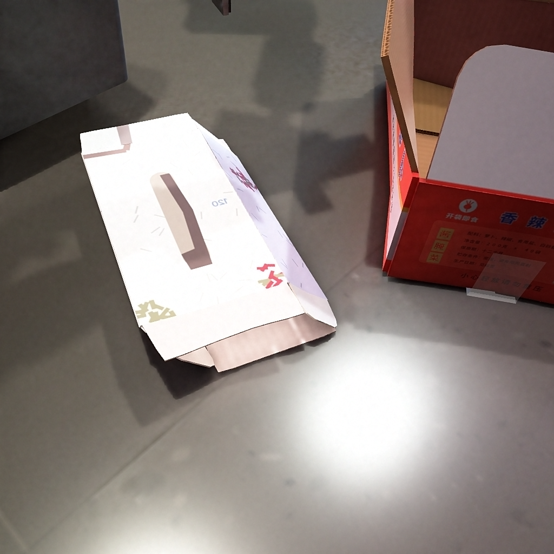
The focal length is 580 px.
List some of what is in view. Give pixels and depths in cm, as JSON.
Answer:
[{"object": "small white patterned carton", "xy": [187, 271], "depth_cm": 45.8}]

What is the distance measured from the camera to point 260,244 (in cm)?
48.3

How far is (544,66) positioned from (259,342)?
0.955 ft

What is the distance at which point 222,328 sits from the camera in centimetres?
42.9

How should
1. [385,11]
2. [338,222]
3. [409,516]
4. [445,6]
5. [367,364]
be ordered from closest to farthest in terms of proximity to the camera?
[409,516] → [367,364] → [338,222] → [445,6] → [385,11]

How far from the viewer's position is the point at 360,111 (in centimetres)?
68.8

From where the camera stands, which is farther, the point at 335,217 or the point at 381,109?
the point at 381,109

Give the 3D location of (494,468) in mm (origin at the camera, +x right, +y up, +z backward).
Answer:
(162, -142, -434)

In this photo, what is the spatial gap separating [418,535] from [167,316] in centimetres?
23.3

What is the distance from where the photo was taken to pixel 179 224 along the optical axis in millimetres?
488

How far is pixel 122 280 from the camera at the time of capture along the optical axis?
509mm

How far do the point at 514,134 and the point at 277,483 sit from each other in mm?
301

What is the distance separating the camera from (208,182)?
0.522 m

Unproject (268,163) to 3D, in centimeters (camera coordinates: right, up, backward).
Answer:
(-0.9, 12.1, -61.9)

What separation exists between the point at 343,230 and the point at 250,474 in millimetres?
256

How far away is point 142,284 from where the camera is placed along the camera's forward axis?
0.444 metres

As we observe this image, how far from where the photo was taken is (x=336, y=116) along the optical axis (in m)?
0.678

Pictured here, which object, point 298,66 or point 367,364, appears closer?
point 367,364
